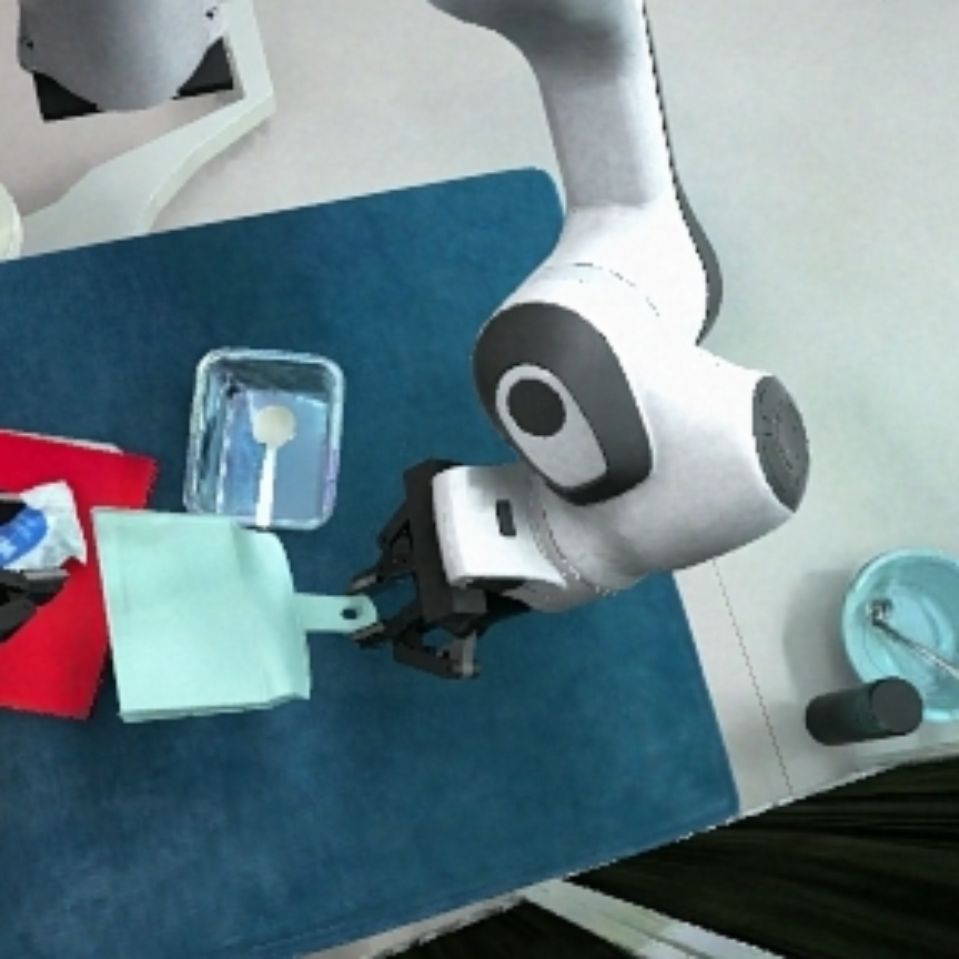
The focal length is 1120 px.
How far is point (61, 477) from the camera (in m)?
0.887
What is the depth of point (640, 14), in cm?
54.5
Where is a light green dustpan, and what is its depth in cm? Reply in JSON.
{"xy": [234, 627], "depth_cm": 69.0}
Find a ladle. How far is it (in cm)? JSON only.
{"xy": [880, 614], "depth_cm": 168.3}
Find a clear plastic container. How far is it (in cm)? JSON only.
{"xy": [218, 487], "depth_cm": 90.5}
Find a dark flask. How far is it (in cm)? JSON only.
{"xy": [860, 717], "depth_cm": 145.0}
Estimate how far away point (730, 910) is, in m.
0.890
